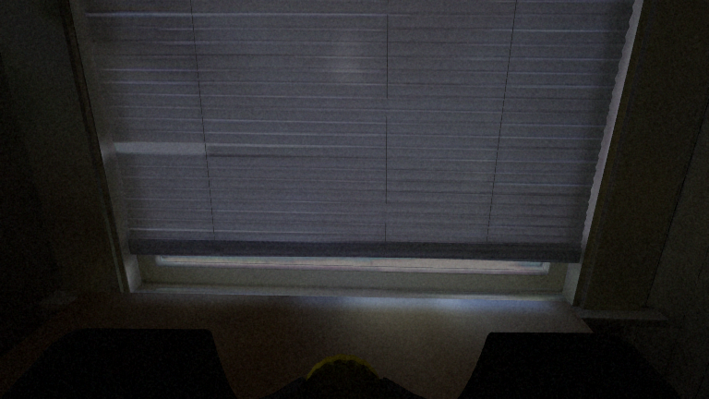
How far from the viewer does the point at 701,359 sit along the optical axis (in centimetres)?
79.1

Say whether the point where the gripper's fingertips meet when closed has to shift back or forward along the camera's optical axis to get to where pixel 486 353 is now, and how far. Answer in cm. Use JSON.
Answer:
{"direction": "back", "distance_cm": 9.9}

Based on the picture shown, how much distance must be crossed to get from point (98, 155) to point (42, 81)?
13.9 centimetres

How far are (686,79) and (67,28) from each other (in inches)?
38.73

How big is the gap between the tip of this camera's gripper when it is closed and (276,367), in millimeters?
431

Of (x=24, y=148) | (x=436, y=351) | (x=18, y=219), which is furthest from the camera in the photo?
(x=18, y=219)

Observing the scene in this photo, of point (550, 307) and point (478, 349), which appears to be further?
point (550, 307)

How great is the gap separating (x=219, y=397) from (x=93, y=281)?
85.7 centimetres

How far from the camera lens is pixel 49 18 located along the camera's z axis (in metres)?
0.591

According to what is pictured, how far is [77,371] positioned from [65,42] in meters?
0.754

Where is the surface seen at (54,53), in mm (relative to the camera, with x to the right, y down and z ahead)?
(-481, -235, 607)

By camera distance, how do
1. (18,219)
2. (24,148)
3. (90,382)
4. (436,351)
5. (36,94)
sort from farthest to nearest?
(18,219) → (24,148) → (36,94) → (436,351) → (90,382)

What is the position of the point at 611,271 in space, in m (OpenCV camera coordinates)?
(0.481, 0.134, 0.708)

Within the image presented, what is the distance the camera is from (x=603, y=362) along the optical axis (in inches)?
1.86

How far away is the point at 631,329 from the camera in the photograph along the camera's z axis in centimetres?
77.1

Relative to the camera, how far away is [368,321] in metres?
0.635

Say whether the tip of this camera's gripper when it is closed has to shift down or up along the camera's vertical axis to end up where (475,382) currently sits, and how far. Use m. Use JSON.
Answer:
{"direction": "up", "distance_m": 0.048}

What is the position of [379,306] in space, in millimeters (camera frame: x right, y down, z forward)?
(45, 191, 678)

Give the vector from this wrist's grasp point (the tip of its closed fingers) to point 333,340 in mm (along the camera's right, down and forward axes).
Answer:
(-27, 145, 439)

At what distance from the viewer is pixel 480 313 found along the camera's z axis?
65.9 cm

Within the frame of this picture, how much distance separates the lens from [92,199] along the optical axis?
0.687m

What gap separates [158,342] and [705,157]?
0.880 metres

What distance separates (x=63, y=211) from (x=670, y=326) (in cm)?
120.2

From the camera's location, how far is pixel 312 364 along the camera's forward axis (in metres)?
0.542

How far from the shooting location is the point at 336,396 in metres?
0.151

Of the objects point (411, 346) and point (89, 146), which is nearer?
point (411, 346)
